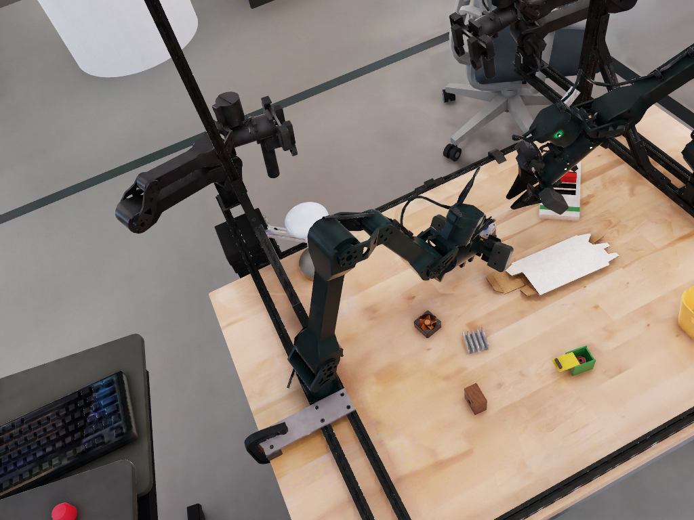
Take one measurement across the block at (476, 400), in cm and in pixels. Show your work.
Physical span ≈ 5.5 cm
Edges: (468, 386), (483, 411)
Span in the image = √((483 - 468)² + (411 - 386)²) = 29 px
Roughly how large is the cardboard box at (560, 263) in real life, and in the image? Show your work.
Physical span ≈ 25.7 cm
Edges: (496, 291), (607, 243)
Span in the image = √((607 - 496)² + (291 - 243)²) = 121 px
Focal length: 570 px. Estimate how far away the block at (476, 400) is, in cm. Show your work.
Depth = focal length · physical span / span in the image = 570 · 5.5 / 29 = 108.1 cm
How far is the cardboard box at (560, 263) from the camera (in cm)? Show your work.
Depth = focal length · physical span / span in the image = 570 · 25.7 / 121 = 121.1 cm
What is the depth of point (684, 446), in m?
1.753
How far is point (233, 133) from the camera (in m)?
1.350
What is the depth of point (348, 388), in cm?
114.6
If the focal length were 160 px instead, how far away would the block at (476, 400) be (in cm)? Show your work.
Depth = focal length · physical span / span in the image = 160 · 5.5 / 29 = 30.3 cm
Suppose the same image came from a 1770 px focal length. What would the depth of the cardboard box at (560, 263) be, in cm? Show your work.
Depth = focal length · physical span / span in the image = 1770 · 25.7 / 121 = 375.9 cm
